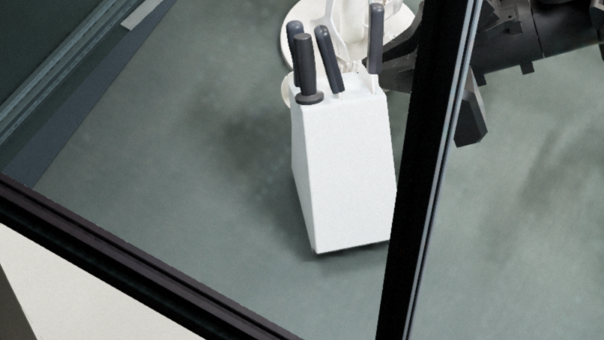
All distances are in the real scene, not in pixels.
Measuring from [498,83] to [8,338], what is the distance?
756 mm

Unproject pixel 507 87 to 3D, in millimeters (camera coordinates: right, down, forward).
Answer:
(198, -79, 1040)

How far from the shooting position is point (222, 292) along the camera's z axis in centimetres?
91.9

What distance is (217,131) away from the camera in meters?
1.011

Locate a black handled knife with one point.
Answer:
(367,73)

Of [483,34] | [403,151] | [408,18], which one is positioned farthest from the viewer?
[408,18]

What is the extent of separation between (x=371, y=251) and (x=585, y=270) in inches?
7.30

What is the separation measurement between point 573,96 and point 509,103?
0.063 meters

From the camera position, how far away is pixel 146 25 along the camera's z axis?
1.083 meters

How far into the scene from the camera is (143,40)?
1073 millimetres

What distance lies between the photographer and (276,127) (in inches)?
39.91

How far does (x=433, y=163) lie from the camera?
55.1 centimetres

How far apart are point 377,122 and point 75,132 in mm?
304

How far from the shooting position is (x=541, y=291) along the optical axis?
91.9 centimetres

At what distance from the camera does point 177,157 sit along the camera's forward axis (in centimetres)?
99.5

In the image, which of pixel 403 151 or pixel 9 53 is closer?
pixel 403 151

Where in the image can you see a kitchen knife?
(337, 85)

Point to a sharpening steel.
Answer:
(302, 62)

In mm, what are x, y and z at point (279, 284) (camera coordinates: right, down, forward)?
(-19, 97, 923)

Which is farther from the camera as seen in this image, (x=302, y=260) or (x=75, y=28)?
(x=75, y=28)
